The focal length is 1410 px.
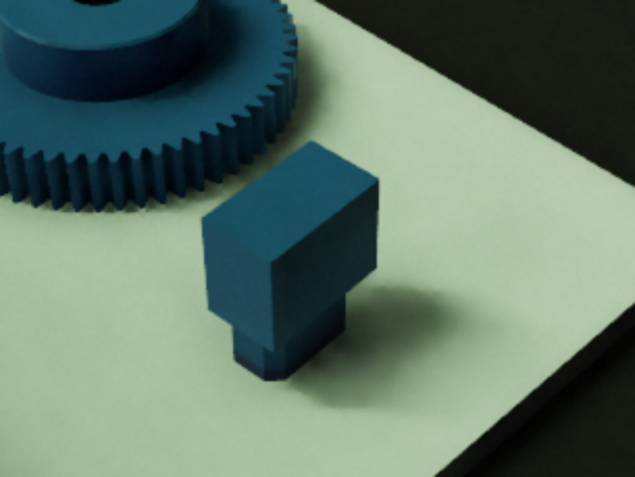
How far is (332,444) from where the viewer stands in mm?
187

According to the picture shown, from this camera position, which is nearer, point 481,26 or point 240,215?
point 240,215

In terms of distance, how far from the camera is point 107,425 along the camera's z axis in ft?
0.622

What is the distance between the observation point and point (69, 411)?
0.191 meters

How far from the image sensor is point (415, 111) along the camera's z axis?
0.238 meters

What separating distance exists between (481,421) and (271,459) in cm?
2.8

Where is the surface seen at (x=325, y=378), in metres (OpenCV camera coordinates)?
(0.001, 0.019, 0.195)

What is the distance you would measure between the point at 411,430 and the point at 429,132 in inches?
2.48

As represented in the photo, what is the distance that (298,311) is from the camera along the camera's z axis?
184 millimetres

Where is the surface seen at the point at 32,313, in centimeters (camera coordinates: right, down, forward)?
(-4.0, 1.1, 20.4)

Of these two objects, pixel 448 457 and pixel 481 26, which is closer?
pixel 448 457

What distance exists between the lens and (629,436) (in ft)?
0.640

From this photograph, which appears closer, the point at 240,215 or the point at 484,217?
the point at 240,215

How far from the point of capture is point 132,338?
20.1cm

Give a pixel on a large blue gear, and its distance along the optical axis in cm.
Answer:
(80, 98), 22.3 cm

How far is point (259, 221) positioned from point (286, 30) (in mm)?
68

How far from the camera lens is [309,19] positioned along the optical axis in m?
0.257

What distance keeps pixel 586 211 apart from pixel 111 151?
7.3 cm
